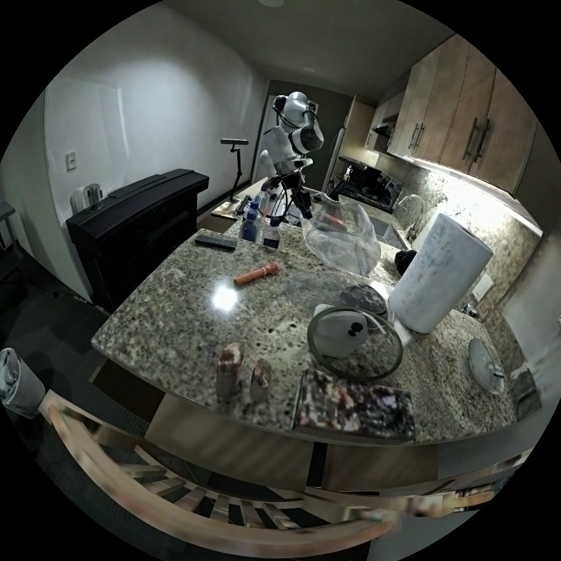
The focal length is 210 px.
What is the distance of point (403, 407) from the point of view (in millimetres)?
256

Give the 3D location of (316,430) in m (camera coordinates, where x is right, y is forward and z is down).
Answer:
(0.048, 0.227, 0.200)

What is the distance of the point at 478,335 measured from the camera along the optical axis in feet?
1.709

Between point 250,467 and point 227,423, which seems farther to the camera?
point 227,423

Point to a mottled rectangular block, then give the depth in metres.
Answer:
[369, 404], 0.258 metres

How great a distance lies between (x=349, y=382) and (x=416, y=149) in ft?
4.623

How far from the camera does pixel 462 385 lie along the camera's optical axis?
352 mm

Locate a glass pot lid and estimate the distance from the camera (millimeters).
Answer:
(373, 341), 326 millimeters

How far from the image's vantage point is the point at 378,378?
289 mm

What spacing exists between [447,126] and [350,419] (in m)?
1.251

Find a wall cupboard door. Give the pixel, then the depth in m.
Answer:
[484, 169], 0.400 m

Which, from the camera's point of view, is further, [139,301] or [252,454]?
[252,454]

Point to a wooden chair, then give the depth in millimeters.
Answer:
(207,439), 435 millimeters

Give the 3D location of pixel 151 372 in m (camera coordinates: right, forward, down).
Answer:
(-0.212, 0.276, 0.152)

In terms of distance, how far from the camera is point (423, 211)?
1.210m

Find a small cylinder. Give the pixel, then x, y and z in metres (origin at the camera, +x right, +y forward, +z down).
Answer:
[261, 389], at (-0.026, 0.255, 0.146)

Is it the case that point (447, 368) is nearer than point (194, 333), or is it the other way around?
point (194, 333)

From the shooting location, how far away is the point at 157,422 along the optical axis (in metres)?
0.427

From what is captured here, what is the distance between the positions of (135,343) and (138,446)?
27.2cm

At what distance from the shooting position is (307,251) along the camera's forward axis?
0.889 meters

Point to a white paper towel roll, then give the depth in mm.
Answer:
(437, 282), 389 mm

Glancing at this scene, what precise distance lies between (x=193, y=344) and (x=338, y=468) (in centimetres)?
55.2

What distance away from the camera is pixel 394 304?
1.662ft
